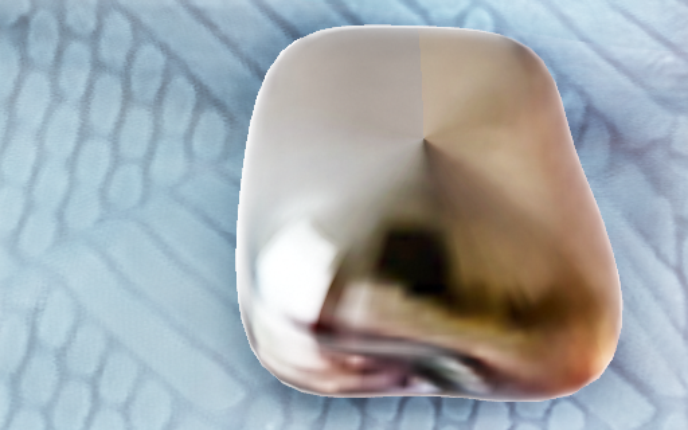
What depth would a depth sensor at the camera report for point 34,274? I need it in cm. No need to be exact. 57cm
How far does point 582,15 lie from the point of view of this shot? I need it in cm. No need to be exact. 59cm
What is the direct line distance between point 487,36 and point 582,15? I need it in cm. No need to be exact. 3cm
